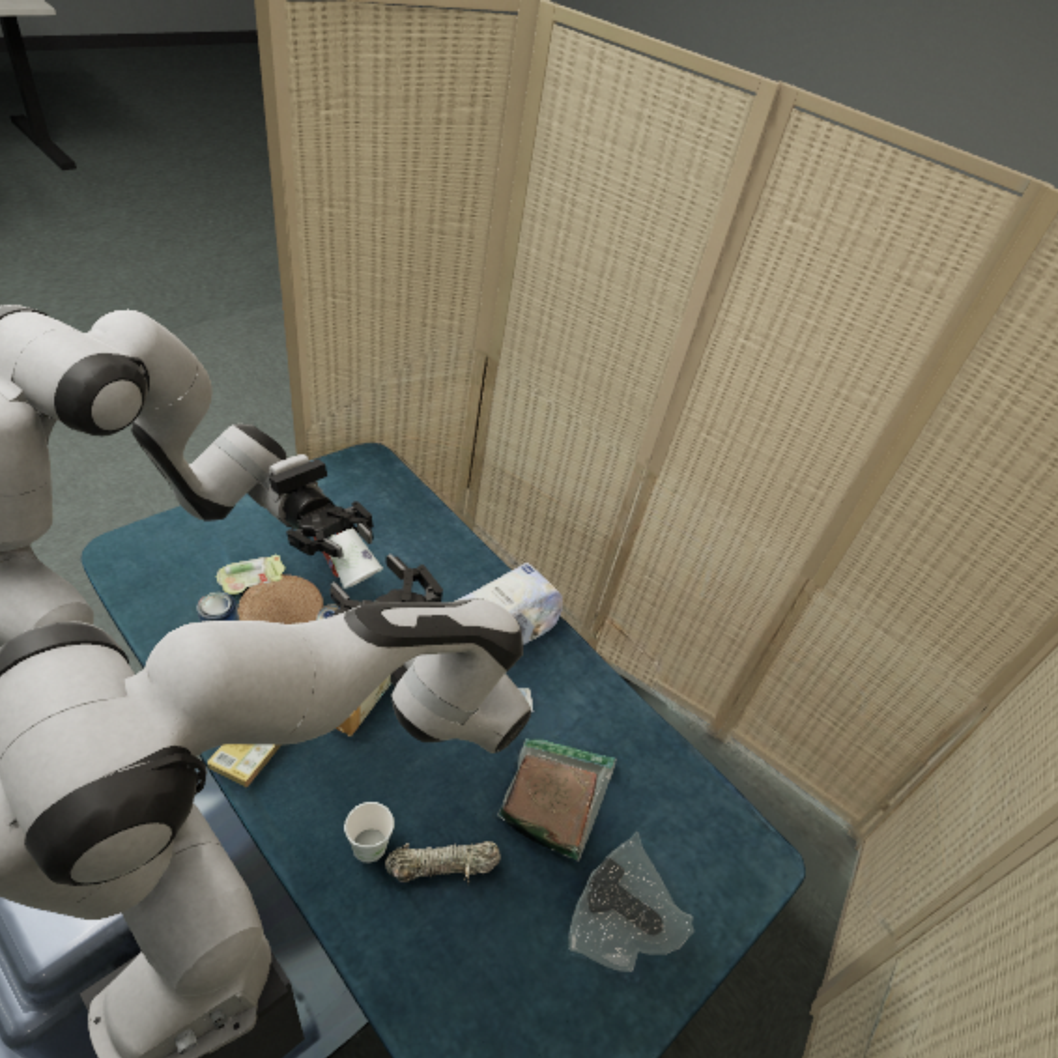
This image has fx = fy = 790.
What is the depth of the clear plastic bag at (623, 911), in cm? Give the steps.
Physical size ≈ 18.6 cm
Edges: (570, 946), (665, 885)
Apparent size = sqrt((665 - 570)^2 + (946 - 885)^2) = 113 px
Depth = focal length * physical size / apparent size = 790 * 18.6 / 113 = 130.0 cm
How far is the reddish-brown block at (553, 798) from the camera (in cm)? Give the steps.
Physical size ≈ 18.8 cm
Edges: (537, 843), (572, 747)
Apparent size = sqrt((572 - 537)^2 + (843 - 747)^2) = 102 px
Depth = focal length * physical size / apparent size = 790 * 18.8 / 102 = 145.6 cm
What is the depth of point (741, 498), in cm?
190.6
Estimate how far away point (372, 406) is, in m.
1.919
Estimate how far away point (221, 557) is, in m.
1.621
